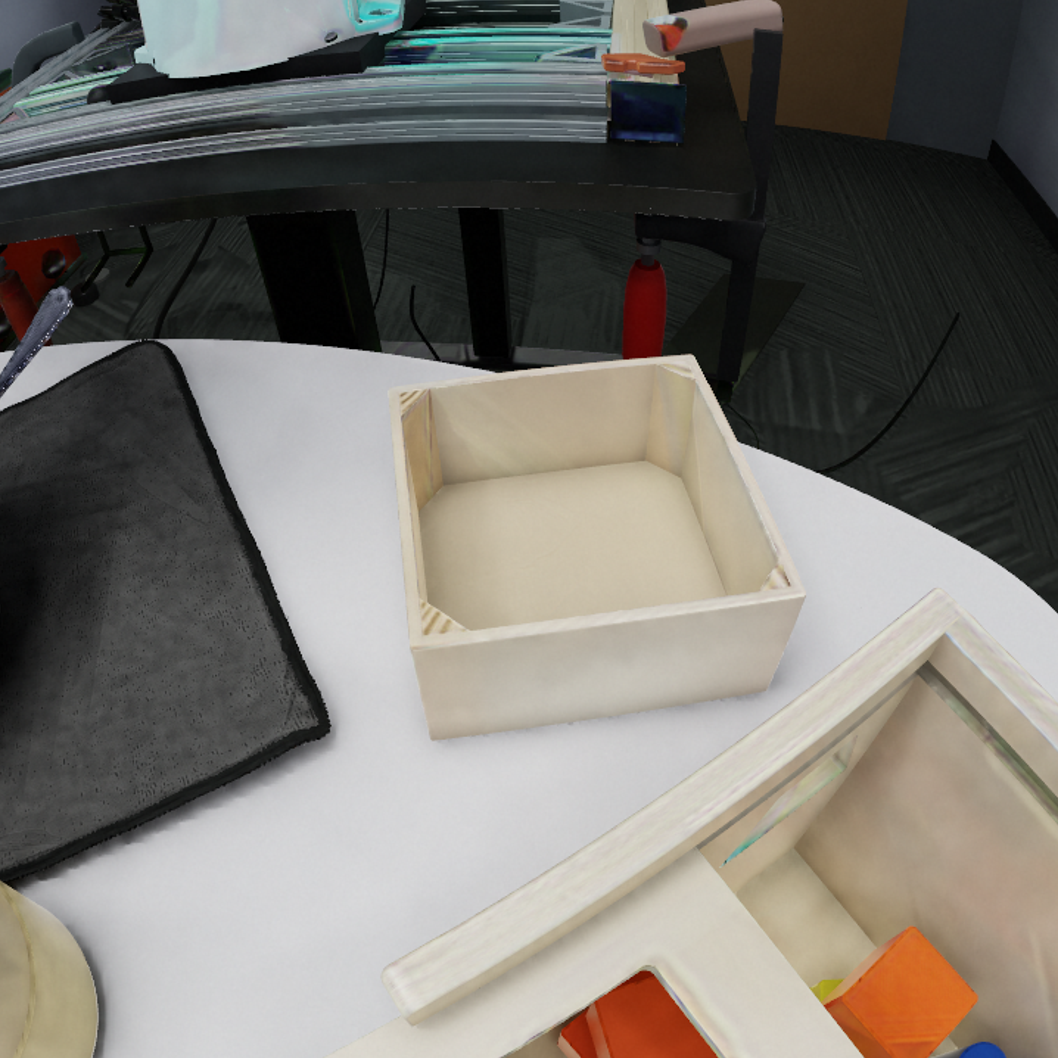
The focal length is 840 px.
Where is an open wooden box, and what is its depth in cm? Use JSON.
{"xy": [681, 594], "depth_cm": 33.0}
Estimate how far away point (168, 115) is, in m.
0.427
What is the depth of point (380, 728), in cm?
31.4
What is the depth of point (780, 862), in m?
0.246
